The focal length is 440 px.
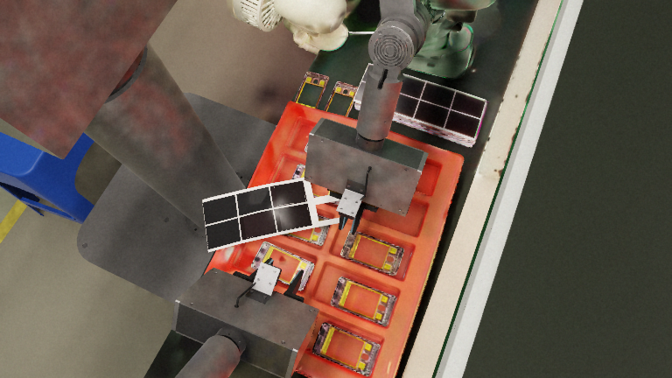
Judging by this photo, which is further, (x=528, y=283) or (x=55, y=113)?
(x=55, y=113)

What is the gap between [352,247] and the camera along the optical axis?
720 mm

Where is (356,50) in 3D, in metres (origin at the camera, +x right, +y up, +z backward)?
(0.043, 0.288, -0.911)

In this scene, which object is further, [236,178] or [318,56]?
[236,178]

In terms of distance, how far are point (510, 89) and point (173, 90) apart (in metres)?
0.623

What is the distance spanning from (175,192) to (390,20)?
55.0cm

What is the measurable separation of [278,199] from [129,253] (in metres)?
0.592

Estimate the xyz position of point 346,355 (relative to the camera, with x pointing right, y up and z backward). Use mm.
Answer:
(15, -253, -665)

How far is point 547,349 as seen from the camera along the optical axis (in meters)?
0.241

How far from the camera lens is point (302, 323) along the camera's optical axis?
51.6cm

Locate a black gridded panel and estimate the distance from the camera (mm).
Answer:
(416,104), 840 mm

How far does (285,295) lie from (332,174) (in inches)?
6.71

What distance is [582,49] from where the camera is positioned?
30.8 cm

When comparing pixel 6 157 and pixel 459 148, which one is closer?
pixel 459 148

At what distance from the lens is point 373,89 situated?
1.630 feet

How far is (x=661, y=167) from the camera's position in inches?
10.81

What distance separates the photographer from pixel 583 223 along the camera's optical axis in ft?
0.867

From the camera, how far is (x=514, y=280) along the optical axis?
10.01 inches
